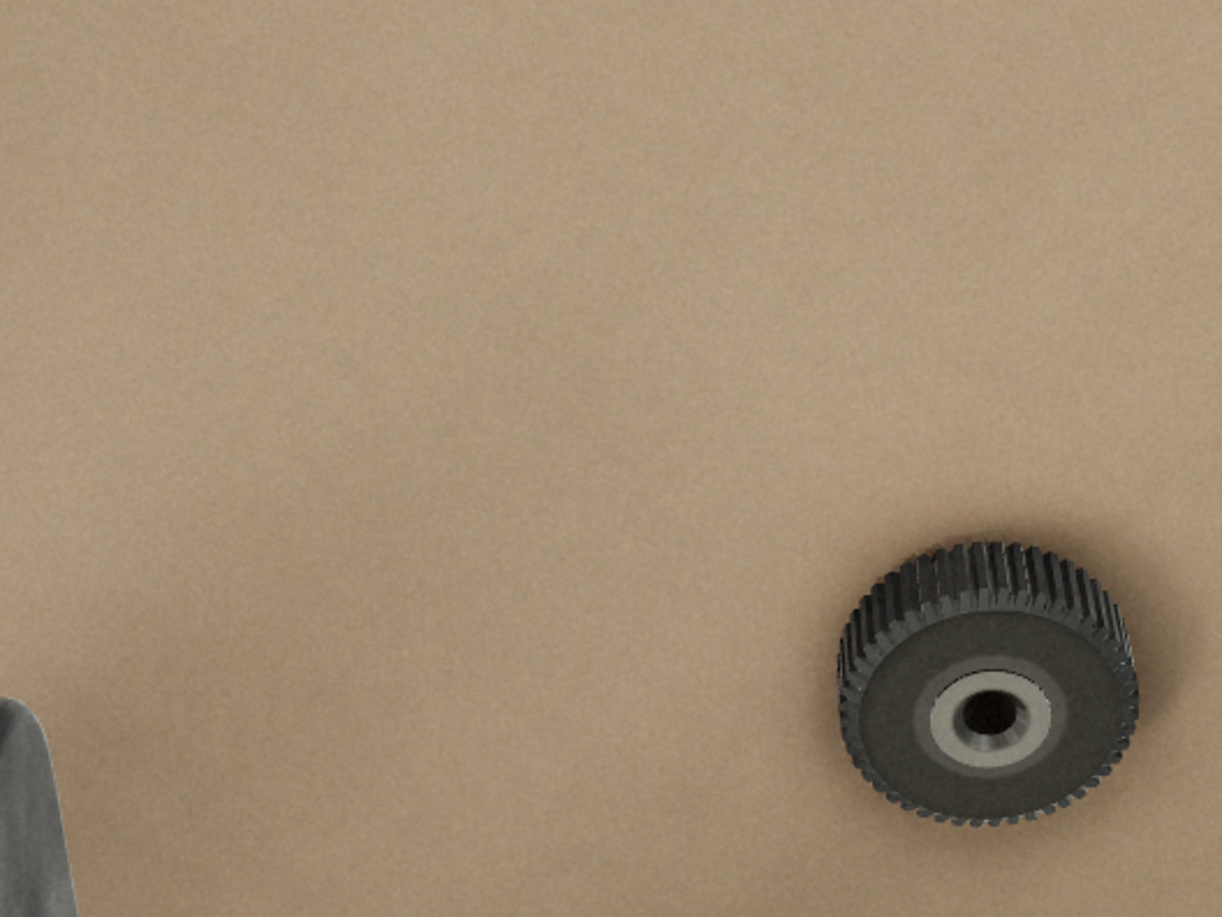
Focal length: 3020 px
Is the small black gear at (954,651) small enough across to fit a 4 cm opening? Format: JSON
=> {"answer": true}
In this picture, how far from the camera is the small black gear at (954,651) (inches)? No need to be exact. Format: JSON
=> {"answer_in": 8}
